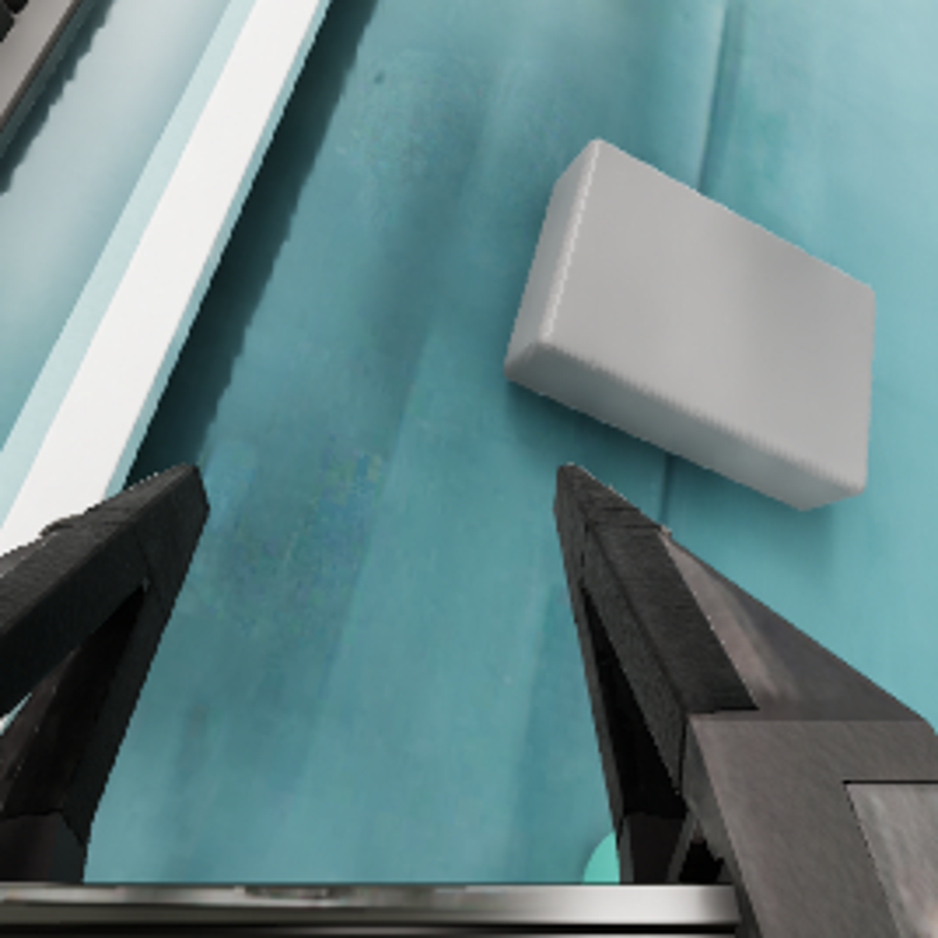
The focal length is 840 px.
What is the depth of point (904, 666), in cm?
30.9
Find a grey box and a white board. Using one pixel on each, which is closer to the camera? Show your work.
Grey box: at (649, 344), depth ≈ 26.9 cm
White board: at (159, 320), depth ≈ 20.0 cm
Compare the depths: 20.0 < 26.9
Closer: white board
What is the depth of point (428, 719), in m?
0.236
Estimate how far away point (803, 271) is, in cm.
30.9
